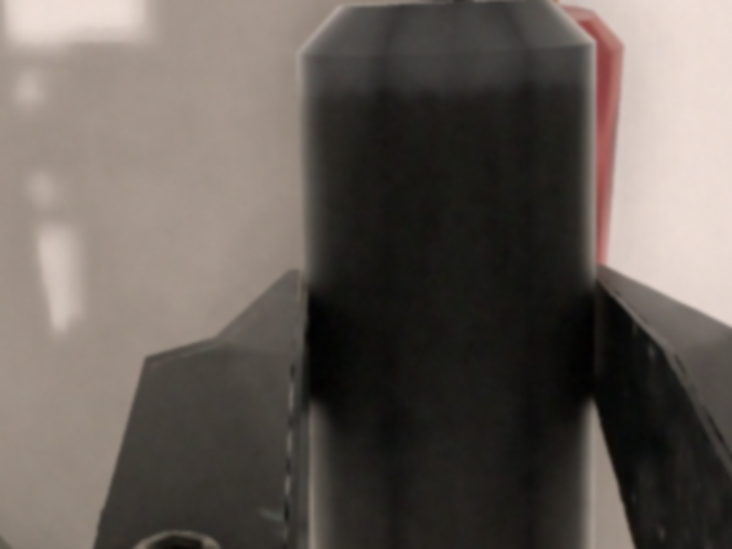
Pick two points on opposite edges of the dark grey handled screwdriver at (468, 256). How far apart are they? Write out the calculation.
Real size ≈ 2.6 cm
Edge pixels: (303, 256), (595, 256)
Size in the image = 595 - 303 = 292 px
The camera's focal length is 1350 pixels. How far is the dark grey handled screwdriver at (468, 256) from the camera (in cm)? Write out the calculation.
Distance from the camera = focal length × real size / size in the image = 1350 × 2.6 / 292 = 12.0 cm
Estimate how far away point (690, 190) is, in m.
0.165
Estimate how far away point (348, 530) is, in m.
0.124
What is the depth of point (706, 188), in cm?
16.5
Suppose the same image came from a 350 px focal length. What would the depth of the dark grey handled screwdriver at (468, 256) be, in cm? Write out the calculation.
Distance from the camera = focal length × real size / size in the image = 350 × 2.6 / 292 = 3.1 cm
